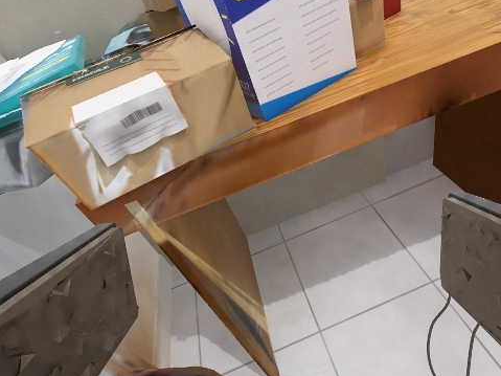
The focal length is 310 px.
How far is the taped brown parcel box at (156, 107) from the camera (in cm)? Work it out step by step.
Actual size ≈ 23.5 cm
Opposite edges: (39, 159), (236, 73)
Size in the image = sqrt((236 - 39)^2 + (159 - 73)^2) = 215 px
Distance from the camera = focal length * actual size / size in the image = 310 * 23.5 / 215 = 33.9 cm
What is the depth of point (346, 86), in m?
0.465
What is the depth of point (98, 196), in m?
0.385
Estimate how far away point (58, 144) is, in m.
0.333
